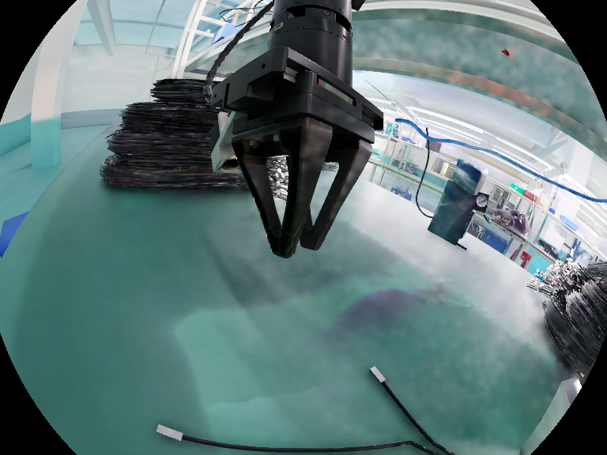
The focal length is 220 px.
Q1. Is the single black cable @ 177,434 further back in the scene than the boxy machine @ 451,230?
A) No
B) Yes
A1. A)

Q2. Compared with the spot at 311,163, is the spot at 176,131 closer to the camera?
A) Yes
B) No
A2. B)

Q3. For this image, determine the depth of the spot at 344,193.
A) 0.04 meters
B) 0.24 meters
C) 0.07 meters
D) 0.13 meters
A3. D)

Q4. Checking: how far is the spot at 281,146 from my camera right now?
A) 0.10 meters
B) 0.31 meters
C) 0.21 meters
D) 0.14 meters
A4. A)

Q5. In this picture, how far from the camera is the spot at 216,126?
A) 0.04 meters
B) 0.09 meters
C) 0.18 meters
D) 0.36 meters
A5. C)

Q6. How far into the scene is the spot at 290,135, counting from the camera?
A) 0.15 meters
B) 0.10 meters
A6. B)

